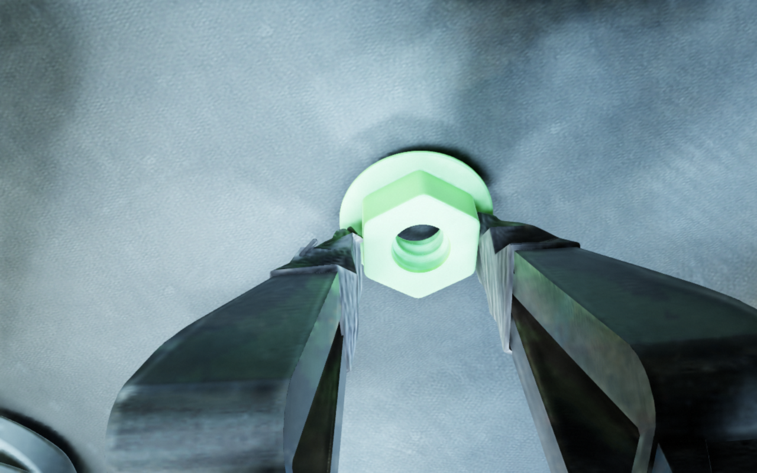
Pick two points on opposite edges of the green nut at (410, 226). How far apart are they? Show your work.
True size ~ 3.1 cm
Endpoints: (391, 287), (435, 152)
Apparent size = sqrt((435 - 391)**2 + (287 - 152)**2) = 142 px
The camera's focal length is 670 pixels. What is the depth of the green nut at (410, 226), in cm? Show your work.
Depth = focal length * true size / apparent size = 670 * 3.1 / 142 = 14.6 cm
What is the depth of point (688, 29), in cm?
13.7
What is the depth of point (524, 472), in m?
0.230
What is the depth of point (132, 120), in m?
0.144
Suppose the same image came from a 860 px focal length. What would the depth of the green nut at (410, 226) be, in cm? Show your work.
Depth = focal length * true size / apparent size = 860 * 3.1 / 142 = 18.8 cm
